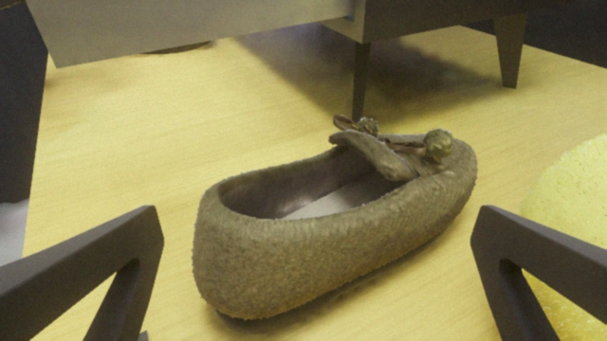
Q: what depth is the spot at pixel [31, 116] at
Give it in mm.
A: 1289 mm.
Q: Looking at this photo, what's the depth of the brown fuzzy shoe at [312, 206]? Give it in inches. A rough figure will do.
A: That's 10 in.
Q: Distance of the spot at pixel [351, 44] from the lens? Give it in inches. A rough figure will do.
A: Estimated at 27 in.
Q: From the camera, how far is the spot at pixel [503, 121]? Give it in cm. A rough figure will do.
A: Around 43 cm.
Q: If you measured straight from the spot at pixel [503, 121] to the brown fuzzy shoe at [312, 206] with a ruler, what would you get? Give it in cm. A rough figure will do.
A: They're about 30 cm apart.
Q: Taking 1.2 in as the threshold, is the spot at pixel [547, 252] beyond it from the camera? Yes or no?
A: yes
